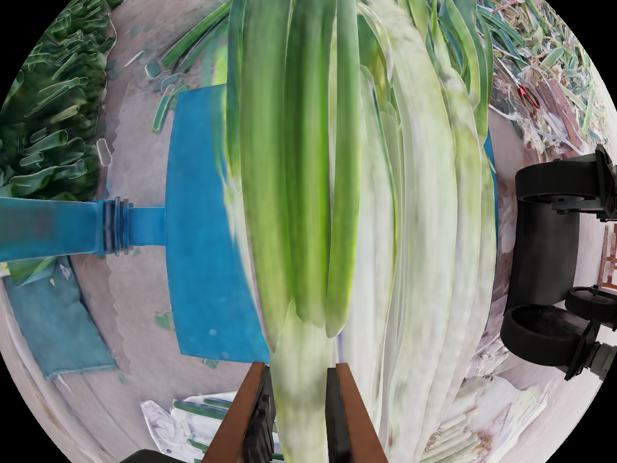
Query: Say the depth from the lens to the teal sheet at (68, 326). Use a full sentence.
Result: The range from the camera to the teal sheet at (68, 326) is 31.3cm.
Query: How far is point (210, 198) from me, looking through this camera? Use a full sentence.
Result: Point (210, 198) has a depth from the camera of 21.5cm.
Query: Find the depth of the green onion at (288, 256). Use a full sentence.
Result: The camera's distance to the green onion at (288, 256) comes out to 6.8cm.
